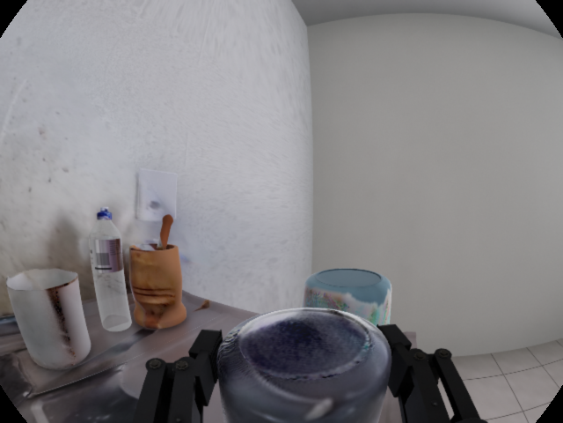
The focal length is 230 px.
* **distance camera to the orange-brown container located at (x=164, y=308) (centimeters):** 35.9
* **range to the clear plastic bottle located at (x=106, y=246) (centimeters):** 30.0
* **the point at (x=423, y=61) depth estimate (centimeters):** 123.6
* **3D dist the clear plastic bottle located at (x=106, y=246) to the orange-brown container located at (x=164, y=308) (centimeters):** 15.7
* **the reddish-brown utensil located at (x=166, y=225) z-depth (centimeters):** 43.8
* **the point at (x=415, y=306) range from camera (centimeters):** 130.3
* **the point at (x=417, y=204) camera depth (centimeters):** 132.2
